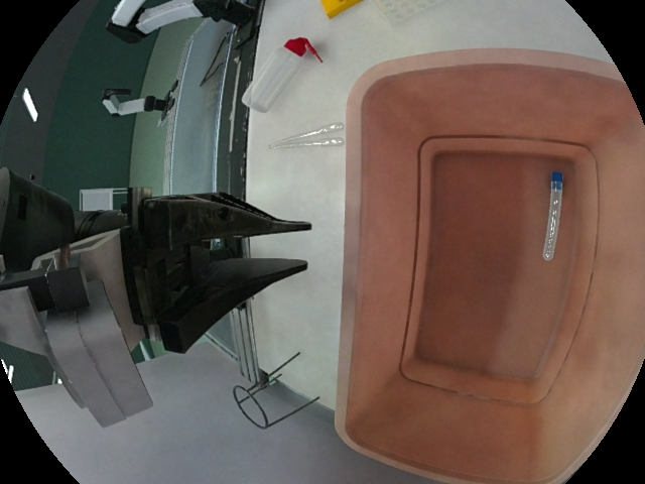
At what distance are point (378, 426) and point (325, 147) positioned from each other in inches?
13.19

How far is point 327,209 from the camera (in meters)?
0.320

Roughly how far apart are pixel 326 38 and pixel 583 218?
16.52 inches

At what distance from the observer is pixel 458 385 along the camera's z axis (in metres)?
0.195

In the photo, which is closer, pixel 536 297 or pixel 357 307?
pixel 357 307

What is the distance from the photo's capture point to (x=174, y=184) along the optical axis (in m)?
0.677

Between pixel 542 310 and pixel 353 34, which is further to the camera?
pixel 353 34

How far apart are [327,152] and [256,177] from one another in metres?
0.158

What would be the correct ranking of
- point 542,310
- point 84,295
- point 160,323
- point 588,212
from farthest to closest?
point 542,310 > point 588,212 > point 160,323 > point 84,295

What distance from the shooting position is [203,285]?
13.2 cm

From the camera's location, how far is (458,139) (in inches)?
6.84

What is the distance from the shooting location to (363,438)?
15.3 centimetres

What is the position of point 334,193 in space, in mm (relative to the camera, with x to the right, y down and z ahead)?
(15, -65, 310)

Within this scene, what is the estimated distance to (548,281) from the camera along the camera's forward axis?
0.158 meters

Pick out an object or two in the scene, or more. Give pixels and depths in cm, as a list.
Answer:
- white wash bottle [268,94]: 32.2 cm
- black ring [264,414]: 27.3 cm
- clear test tube [556,210]: 14.1 cm
- clear pipette [321,143]: 29.8 cm

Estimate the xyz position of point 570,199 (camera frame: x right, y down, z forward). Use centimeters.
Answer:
(24.3, -4.2, 13.6)

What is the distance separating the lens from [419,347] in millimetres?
252

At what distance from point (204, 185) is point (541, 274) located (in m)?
0.657
